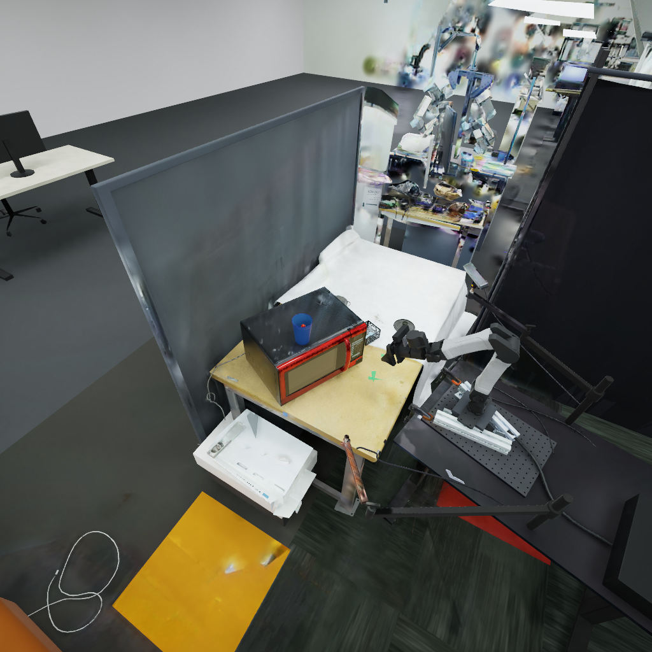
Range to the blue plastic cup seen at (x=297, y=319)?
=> 1.55 m
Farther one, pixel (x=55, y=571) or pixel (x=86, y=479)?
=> Pixel (x=86, y=479)
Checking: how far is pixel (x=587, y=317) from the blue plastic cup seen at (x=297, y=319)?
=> 1.69 m
